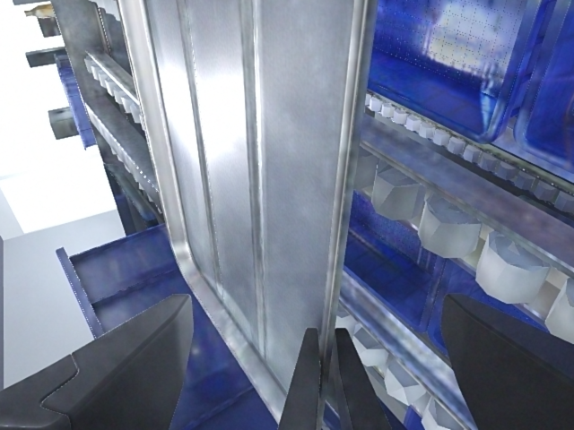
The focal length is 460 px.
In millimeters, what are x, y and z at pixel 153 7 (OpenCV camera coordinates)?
(-53, -82, 182)

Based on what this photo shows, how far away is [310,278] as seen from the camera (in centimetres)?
15.0

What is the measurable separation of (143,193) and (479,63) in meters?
0.743

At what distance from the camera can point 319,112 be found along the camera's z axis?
11.1 cm

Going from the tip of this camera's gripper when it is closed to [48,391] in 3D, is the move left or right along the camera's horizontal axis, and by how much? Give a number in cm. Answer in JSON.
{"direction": "left", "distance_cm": 4.0}

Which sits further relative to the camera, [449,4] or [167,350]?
[449,4]

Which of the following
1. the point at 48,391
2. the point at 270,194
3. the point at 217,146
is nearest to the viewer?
the point at 48,391

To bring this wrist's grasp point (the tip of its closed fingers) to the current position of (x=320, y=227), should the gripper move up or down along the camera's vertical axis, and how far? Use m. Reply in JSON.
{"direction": "up", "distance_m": 0.021}

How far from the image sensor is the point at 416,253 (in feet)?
3.679

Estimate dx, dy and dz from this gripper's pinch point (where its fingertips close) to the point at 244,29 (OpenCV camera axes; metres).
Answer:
(-0.019, -0.076, 0.017)

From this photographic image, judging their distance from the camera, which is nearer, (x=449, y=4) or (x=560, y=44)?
(x=560, y=44)

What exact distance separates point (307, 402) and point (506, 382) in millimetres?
66

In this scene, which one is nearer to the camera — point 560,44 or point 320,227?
point 320,227

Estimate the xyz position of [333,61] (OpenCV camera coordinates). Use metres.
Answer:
(0.010, -0.033, 0.099)

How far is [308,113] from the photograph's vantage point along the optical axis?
4.54 inches

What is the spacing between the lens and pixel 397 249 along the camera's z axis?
3.864ft

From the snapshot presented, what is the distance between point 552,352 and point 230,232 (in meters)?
0.147

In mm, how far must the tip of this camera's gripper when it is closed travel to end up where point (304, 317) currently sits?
57

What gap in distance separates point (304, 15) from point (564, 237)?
167 mm

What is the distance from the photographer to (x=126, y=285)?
2.151 ft

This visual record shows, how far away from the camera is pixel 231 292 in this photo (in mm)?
238

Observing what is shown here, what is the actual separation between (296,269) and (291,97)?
0.062m

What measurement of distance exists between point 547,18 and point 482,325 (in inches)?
27.65

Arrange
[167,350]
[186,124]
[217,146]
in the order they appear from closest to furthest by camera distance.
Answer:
[167,350], [217,146], [186,124]

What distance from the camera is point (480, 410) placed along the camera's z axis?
9.1 cm

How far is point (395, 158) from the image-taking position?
25.6 centimetres

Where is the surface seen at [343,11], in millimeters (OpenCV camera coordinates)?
(11, -41, 91)
